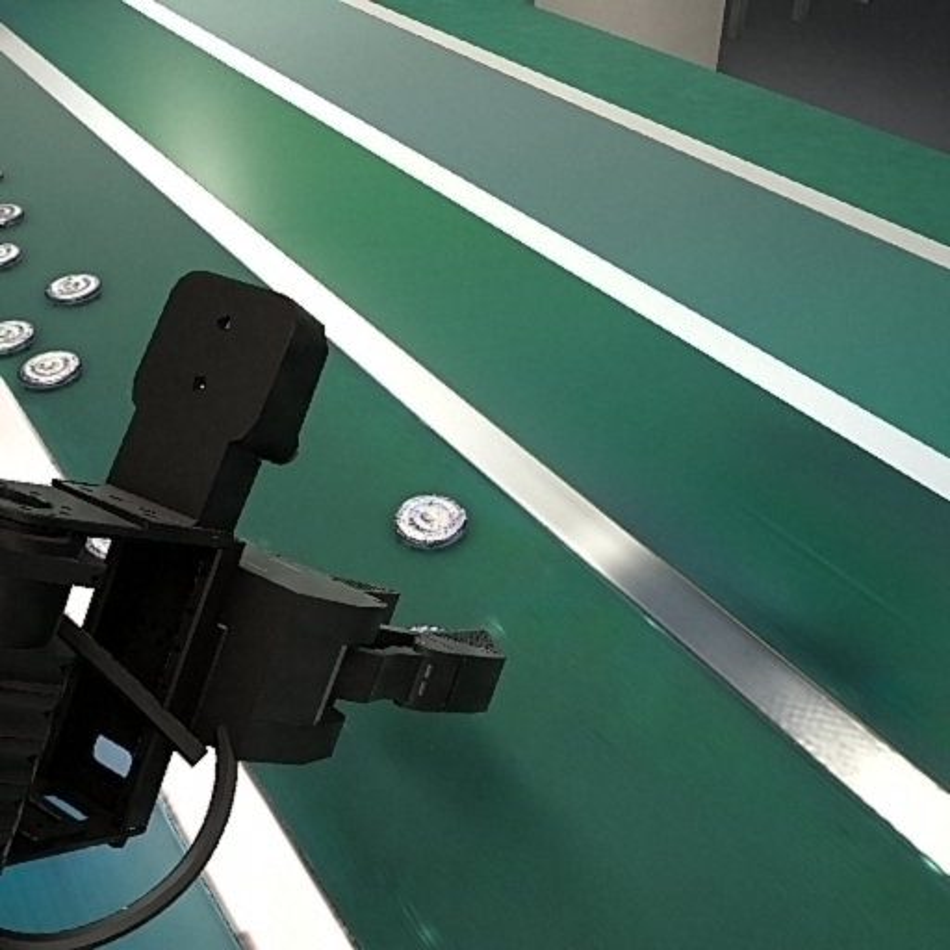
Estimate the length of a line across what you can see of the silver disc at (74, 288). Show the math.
Physical size ≈ 4.8 cm
Edges: (44, 293), (101, 284)
Size in pixels = √((101 - 44)² + (293 - 284)²) = 58 px
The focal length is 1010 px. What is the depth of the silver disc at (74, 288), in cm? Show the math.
Distance from the camera = focal length · physical size / size in pixels = 1010 · 4.8 / 58 = 83.6 cm
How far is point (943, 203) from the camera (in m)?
1.003
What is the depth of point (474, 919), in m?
0.446
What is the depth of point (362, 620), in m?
0.327
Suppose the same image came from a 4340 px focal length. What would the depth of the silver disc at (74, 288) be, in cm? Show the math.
Distance from the camera = focal length · physical size / size in pixels = 4340 · 4.8 / 58 = 359.2 cm
